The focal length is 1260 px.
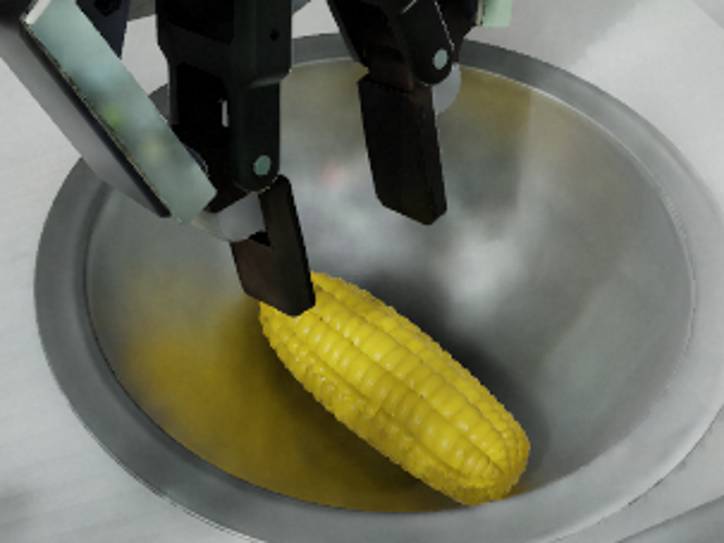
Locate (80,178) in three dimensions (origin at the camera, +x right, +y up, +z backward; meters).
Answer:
(-0.070, 0.023, -0.309)

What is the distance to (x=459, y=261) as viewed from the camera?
365mm

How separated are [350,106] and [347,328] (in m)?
0.07

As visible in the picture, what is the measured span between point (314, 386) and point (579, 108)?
10.1 cm

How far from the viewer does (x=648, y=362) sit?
0.31 metres

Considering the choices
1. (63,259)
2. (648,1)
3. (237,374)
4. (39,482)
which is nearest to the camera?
(39,482)

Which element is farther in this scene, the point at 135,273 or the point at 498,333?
the point at 498,333

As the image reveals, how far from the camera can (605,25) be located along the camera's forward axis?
36.2 cm

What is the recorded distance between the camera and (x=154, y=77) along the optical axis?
0.34 meters

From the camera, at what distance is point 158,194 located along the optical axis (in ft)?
0.82

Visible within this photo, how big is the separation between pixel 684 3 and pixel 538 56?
2.04 inches

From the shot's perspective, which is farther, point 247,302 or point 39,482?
point 247,302

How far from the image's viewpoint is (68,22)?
0.22 metres

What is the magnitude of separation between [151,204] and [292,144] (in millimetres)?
108

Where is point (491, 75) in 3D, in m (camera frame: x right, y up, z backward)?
(0.035, 0.053, -0.342)

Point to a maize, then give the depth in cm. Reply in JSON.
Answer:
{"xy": [369, 379], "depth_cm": 31.9}

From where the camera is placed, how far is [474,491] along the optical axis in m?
0.31

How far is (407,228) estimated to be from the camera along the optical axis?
1.207 feet
